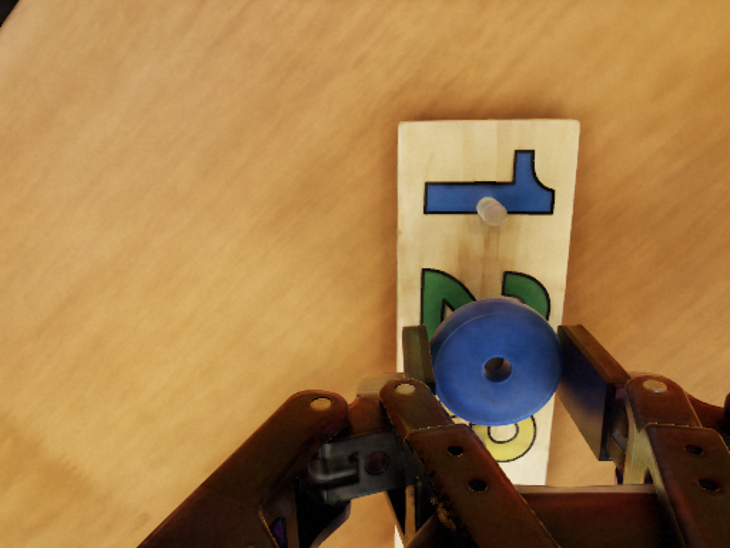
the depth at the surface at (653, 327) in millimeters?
Its depth is about 193mm.
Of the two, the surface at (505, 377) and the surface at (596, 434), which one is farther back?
I think the surface at (505, 377).
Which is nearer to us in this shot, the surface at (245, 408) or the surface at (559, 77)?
It looks like the surface at (559, 77) is nearer.
